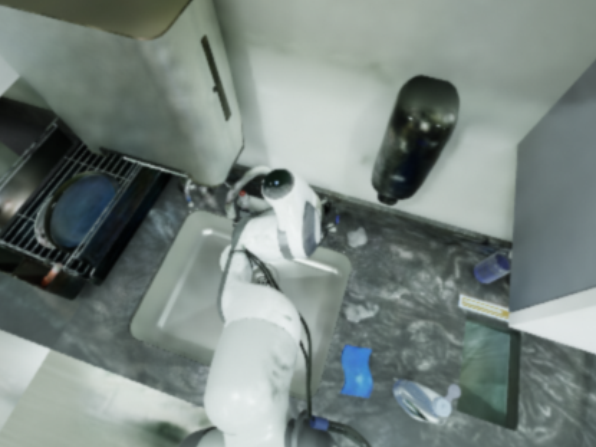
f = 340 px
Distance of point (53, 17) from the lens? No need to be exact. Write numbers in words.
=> Forty-two centimetres
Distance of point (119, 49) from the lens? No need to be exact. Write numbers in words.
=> Forty-four centimetres
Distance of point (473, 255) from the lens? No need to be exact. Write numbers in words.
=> One hundred centimetres
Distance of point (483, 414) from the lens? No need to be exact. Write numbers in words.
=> One hundred one centimetres
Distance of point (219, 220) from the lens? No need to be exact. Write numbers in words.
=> One hundred thirteen centimetres
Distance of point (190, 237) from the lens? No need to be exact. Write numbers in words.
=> One hundred fifteen centimetres
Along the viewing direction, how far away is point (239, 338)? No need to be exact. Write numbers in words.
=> Forty-five centimetres
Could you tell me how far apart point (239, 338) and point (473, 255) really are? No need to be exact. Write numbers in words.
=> Eighty-one centimetres
